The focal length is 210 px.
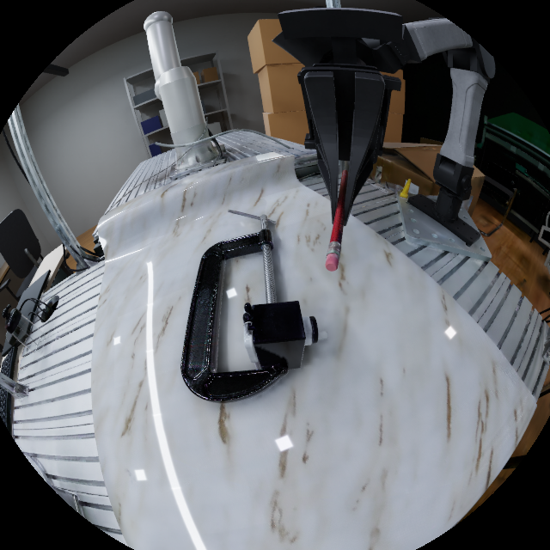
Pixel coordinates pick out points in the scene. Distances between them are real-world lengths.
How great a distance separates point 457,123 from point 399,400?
46.7 centimetres

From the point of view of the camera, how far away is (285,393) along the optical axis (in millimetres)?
220

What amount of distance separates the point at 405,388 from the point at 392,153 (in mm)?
1168

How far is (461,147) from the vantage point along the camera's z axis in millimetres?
234

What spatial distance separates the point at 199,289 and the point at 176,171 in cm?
54.0

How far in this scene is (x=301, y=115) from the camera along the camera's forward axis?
1.435 metres

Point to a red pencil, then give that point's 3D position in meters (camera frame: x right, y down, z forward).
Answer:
[332,252], at (0.032, -0.013, 0.116)

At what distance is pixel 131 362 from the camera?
0.260 metres

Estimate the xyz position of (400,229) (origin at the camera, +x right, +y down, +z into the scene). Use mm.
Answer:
(269, -97, 397)

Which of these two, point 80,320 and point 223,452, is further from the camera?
point 80,320

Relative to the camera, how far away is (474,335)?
0.697 ft

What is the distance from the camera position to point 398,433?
6.36 inches

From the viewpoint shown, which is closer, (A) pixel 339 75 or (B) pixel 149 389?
(A) pixel 339 75

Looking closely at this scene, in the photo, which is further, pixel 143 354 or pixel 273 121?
pixel 273 121

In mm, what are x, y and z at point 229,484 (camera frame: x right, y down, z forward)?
(-49, 225, 146)

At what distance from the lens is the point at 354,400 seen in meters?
0.201

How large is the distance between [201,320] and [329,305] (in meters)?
0.184

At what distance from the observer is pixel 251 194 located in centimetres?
56.1
